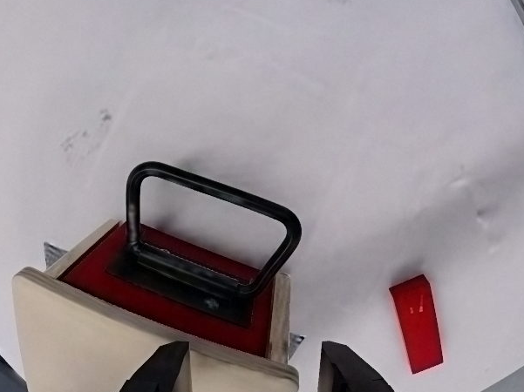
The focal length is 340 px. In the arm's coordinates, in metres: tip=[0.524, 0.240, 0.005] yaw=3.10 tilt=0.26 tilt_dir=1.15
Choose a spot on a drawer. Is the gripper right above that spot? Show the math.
Drawer: pixel (208, 299)
Spot straight below the gripper: (264, 287)
Gap right in the picture ~ -0.030 m
Gap up in the picture ~ -0.002 m
Picture right, in the arm's axes = (cos(yaw), sin(yaw)) = (cos(3.10), sin(3.10)) = (-0.999, 0.042)
Picture up, in the arm's axes = (-sin(yaw), cos(yaw)) = (-0.042, -0.999)
Move = gap right * picture right + gap up * picture up = -0.030 * (-0.999, 0.042) + (-0.002) * (-0.042, -0.999) = (0.030, 0.001) m
New position = tip + move = (0.524, 0.240) + (0.030, 0.001) = (0.554, 0.241) m
Length of the move = sqrt(0.030**2 + 0.001**2) = 0.030 m
Lined up (within 0.02 m)? 0.030 >= 0.02, so no
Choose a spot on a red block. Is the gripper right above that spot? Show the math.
Red block: pixel (408, 311)
Spot straight below the gripper: (264, 287)
Gap right in the picture ~ 0.106 m
Gap up in the picture ~ -0.040 m
Picture right, in the arm's axes = (cos(yaw), sin(yaw)) = (cos(3.10), sin(3.10)) = (-0.999, 0.042)
Picture up, in the arm's axes = (-sin(yaw), cos(yaw)) = (-0.042, -0.999)
Move = gap right * picture right + gap up * picture up = 0.106 * (-0.999, 0.042) + (-0.040) * (-0.042, -0.999) = (-0.104, 0.044) m
New position = tip + move = (0.524, 0.240) + (-0.104, 0.044) = (0.420, 0.284) m
Length of the move = sqrt((-0.104)**2 + 0.044**2) = 0.113 m
Lined up (within 0.02 m)? 0.113 >= 0.02, so no
